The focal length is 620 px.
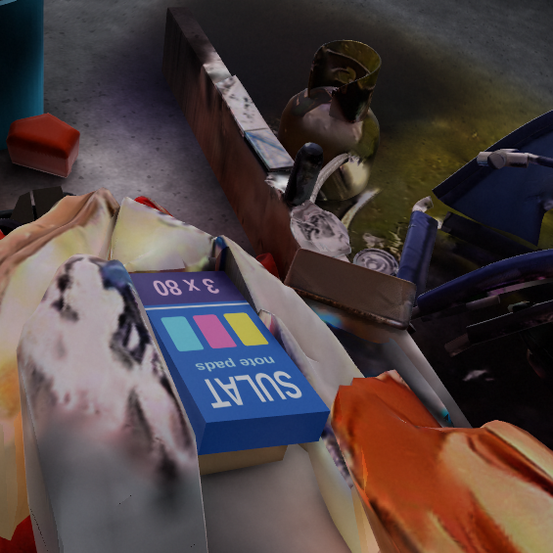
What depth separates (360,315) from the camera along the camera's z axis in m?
0.767

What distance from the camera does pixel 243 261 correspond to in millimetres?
663

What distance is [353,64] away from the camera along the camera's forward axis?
5.268 feet

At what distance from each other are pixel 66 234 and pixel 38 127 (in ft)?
3.119

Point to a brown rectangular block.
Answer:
(367, 300)

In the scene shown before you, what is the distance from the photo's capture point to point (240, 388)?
1.786 ft

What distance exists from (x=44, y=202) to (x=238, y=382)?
859 millimetres

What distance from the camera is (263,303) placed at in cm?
64.8

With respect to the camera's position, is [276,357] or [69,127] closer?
[276,357]

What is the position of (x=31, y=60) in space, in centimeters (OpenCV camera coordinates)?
(-60.4, -53.5, 153.2)

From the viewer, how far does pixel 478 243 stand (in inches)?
61.12

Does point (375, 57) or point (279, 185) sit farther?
point (375, 57)

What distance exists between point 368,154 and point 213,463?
118.5cm

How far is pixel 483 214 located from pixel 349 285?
2.899ft

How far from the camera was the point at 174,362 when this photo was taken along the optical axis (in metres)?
0.552

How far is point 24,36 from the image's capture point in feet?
4.796

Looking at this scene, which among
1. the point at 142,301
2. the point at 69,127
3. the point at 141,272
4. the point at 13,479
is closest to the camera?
the point at 13,479

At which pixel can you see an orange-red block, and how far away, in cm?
(33, 141), 145.3 cm

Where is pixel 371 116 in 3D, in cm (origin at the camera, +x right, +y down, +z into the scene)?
(25.1, -42.2, 162.3)
